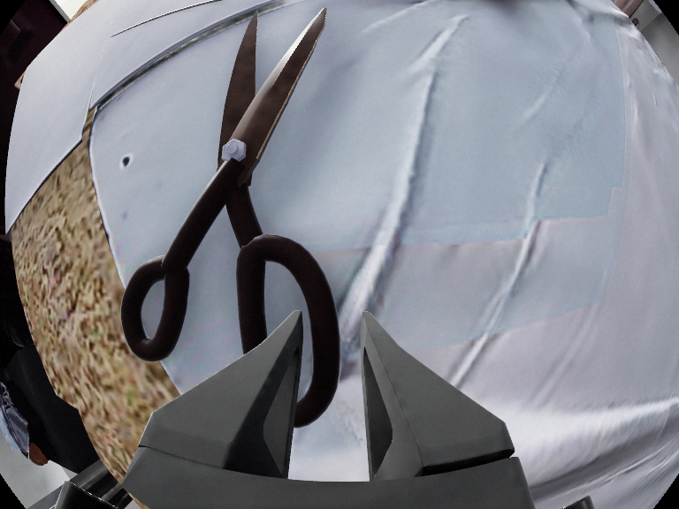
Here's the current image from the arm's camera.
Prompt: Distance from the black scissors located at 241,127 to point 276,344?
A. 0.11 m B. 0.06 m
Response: A

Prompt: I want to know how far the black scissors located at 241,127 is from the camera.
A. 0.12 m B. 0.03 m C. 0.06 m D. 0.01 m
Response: A

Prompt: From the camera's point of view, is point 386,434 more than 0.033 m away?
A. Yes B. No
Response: A

